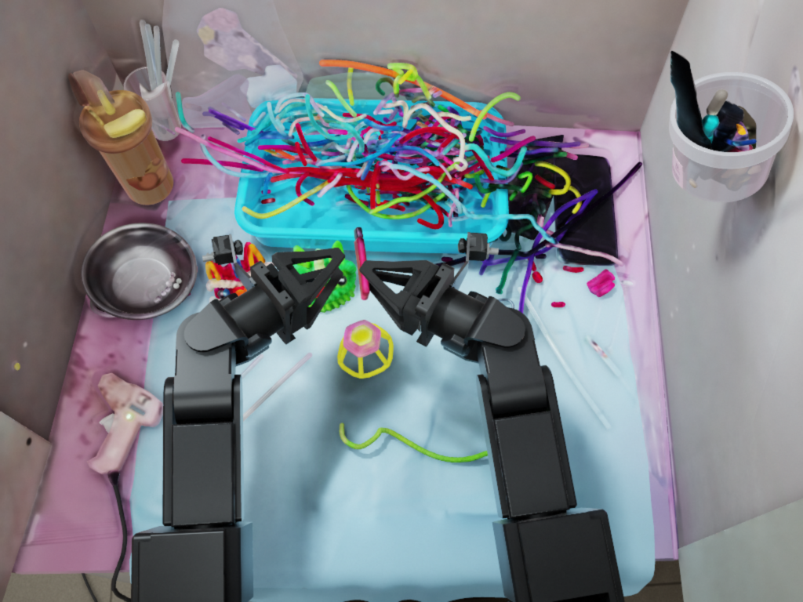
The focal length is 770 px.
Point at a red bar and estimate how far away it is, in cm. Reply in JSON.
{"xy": [360, 248], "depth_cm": 89.3}
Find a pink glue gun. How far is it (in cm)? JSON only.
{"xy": [146, 411], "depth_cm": 98.1}
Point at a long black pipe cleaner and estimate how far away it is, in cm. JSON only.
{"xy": [601, 198], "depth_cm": 110.6}
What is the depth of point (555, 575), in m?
0.745
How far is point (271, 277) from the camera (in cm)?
85.1
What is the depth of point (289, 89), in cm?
111.5
